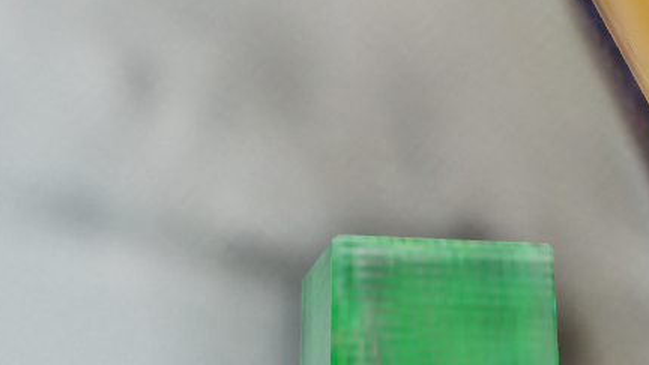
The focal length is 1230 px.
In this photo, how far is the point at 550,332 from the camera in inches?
4.24

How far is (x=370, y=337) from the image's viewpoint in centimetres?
10.5

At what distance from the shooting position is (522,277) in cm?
10.9

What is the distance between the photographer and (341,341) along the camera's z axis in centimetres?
10.5

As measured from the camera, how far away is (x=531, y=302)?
0.108m

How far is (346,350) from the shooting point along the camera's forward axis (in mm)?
105

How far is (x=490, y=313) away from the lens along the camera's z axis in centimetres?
10.7
